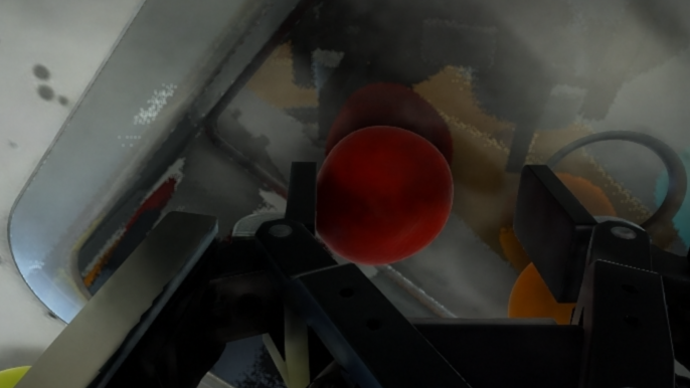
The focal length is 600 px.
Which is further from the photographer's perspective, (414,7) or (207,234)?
(414,7)

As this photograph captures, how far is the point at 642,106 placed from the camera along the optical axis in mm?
164

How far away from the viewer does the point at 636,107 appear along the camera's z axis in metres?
0.17

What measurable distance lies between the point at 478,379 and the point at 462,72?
0.328ft

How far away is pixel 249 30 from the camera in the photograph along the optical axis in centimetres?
9.4

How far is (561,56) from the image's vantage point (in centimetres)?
15.9

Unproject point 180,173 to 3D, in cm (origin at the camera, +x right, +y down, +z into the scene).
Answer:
(-4.7, -0.6, 17.1)

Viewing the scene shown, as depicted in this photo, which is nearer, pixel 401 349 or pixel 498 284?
pixel 401 349

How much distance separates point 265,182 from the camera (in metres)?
0.19

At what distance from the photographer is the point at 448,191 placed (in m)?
0.17

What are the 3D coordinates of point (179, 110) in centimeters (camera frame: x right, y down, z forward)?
(-2.9, -1.5, 10.3)

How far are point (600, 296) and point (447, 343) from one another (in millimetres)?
26

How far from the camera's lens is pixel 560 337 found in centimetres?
9.6

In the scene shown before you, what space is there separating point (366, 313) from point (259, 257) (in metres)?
0.04

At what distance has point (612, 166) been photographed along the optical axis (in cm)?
17.9

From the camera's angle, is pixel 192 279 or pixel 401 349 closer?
pixel 401 349

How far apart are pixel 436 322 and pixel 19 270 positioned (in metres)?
0.10

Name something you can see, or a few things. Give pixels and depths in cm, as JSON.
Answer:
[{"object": "red ball", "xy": [379, 203], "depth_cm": 15.1}]
